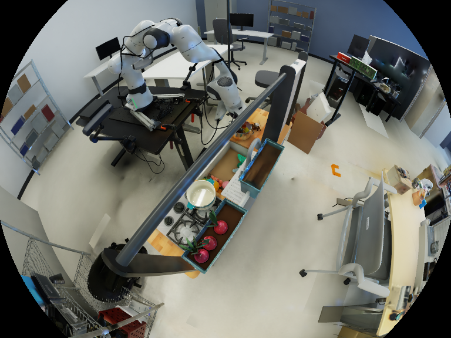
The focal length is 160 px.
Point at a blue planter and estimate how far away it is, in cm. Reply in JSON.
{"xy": [258, 167], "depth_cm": 66.1}
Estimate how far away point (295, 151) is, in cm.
162.1
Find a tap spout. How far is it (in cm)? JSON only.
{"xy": [255, 142], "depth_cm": 64.2}
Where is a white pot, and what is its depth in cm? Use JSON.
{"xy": [198, 193], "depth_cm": 71.6}
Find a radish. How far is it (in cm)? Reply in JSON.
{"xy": [201, 258], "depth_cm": 44.9}
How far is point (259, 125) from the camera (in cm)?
101.2
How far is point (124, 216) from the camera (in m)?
1.256
